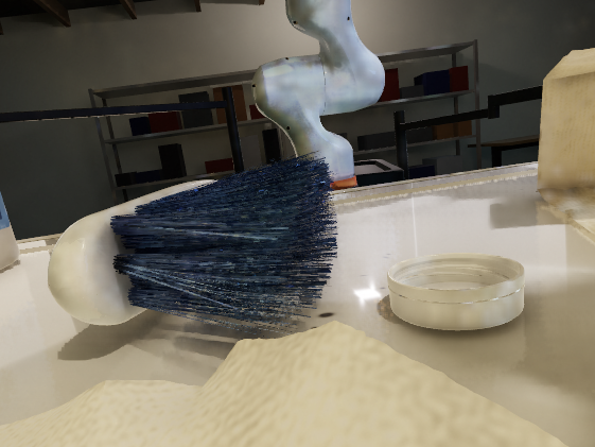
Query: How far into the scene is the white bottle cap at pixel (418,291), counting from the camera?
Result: roughly 10.4 centimetres
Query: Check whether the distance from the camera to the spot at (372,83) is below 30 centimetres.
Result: no
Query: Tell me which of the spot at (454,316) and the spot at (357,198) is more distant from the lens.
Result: the spot at (357,198)
